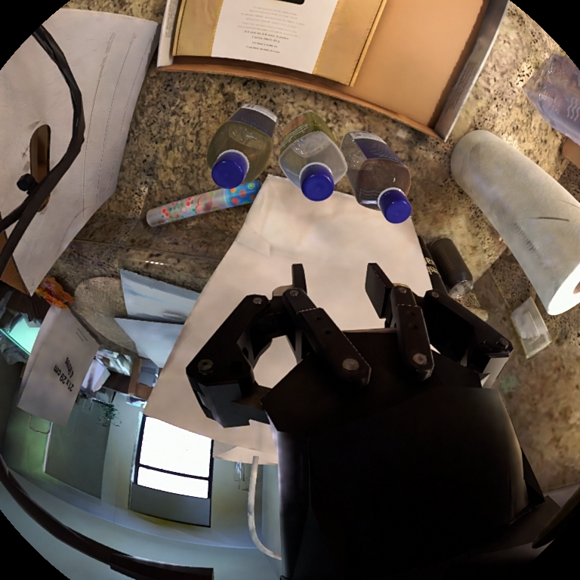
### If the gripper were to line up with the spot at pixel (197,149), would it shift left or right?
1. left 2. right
1

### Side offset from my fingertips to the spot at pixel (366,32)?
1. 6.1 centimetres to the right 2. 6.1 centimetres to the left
1

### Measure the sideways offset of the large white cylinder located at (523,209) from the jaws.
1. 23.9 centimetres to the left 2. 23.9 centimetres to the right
2

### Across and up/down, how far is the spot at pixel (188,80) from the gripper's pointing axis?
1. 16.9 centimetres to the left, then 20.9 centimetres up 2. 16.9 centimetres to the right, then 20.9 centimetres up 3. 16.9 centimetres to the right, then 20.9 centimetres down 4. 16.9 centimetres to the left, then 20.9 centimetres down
1

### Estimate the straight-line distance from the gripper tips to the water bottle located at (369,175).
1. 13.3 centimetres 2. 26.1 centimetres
1

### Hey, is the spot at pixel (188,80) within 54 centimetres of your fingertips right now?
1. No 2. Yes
2

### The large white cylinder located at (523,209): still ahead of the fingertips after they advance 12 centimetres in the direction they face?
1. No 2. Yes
1

